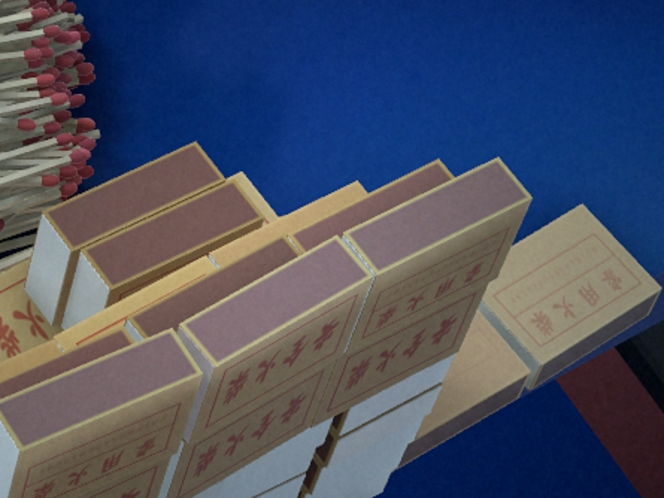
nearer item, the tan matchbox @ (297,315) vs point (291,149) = tan matchbox @ (297,315)
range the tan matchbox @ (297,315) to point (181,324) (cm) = 2.9
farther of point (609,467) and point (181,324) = point (609,467)
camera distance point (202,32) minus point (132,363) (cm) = 24.7
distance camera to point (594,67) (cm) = 106.8
